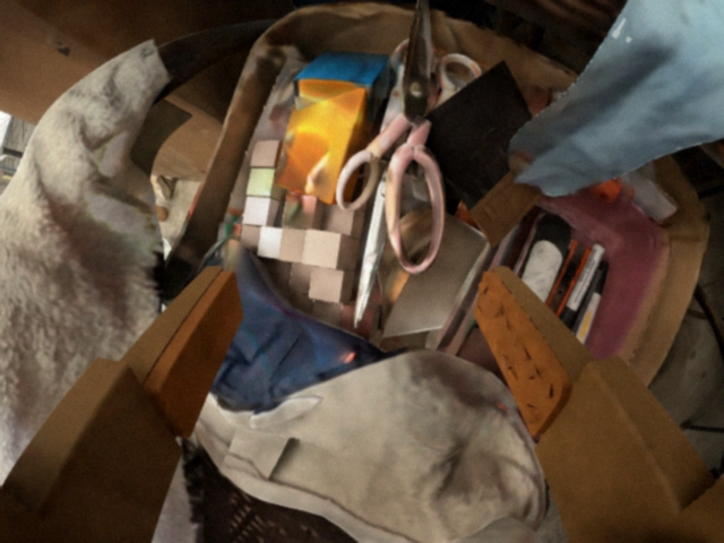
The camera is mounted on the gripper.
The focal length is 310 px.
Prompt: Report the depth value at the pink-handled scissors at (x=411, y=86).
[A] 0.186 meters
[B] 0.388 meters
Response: [A]

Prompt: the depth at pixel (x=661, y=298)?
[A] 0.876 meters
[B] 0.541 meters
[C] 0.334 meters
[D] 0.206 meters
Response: [D]

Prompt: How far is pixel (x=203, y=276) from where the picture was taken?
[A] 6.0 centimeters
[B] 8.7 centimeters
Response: [A]

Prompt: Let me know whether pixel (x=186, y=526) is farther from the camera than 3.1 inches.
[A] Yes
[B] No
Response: [A]

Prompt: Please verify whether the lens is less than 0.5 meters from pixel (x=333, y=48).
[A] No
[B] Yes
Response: [B]

